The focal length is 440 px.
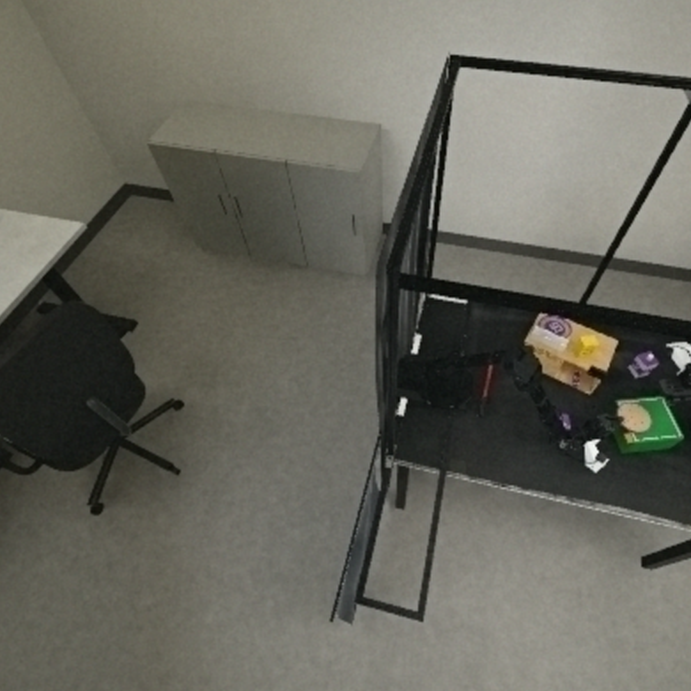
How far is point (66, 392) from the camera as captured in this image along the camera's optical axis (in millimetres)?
1595

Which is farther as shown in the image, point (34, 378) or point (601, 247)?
point (601, 247)

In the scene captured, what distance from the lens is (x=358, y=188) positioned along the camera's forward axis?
232.7cm

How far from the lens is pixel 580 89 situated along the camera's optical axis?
203.7 cm

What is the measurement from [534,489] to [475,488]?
2.542 ft

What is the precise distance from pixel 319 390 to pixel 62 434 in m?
1.176

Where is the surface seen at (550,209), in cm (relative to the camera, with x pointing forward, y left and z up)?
(258.7, -125.1, 81.8)

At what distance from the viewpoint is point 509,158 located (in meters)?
2.415

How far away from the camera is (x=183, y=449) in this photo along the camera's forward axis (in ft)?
7.678

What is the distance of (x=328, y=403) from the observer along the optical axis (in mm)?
2414

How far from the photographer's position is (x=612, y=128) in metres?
2.124

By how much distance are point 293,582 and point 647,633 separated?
1476mm

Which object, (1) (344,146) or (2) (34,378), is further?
(1) (344,146)

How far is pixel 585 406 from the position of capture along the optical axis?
1483mm

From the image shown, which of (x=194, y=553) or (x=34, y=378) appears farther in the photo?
(x=194, y=553)

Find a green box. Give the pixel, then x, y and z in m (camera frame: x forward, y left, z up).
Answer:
(667,426), at (1.325, -1.032, -0.257)

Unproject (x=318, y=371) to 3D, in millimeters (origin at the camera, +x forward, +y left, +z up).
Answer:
(2535, 136, -147)

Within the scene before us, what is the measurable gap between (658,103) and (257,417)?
98.12 inches
